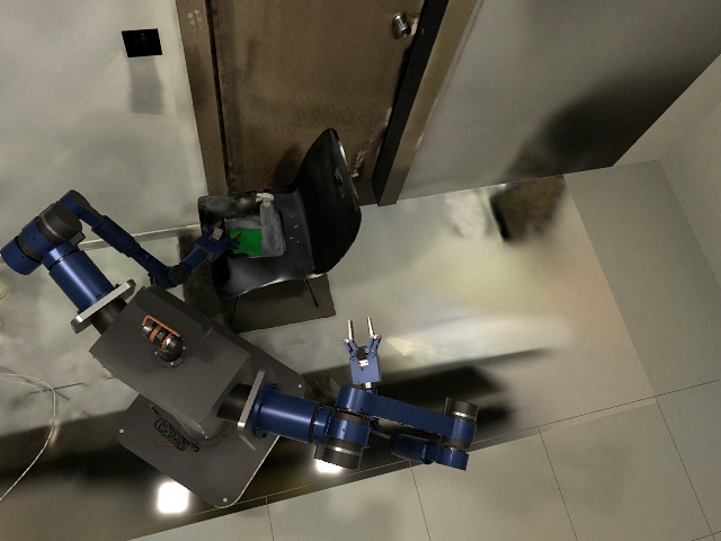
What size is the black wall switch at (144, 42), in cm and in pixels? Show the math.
Physical span ~ 9.6 cm
Edge pixels: (123, 44), (159, 41)
Span in pixels = sqrt((159 - 123)**2 + (44 - 41)**2) = 36 px
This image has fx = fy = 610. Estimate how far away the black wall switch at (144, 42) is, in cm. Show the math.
Distance = focal length * physical span / span in pixels = 610 * 9.6 / 36 = 162.7 cm
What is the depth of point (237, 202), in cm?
237.7
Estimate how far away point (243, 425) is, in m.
1.305
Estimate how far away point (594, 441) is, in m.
2.689
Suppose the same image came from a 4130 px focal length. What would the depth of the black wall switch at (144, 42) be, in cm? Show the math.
Distance = focal length * physical span / span in pixels = 4130 * 9.6 / 36 = 1101.3 cm
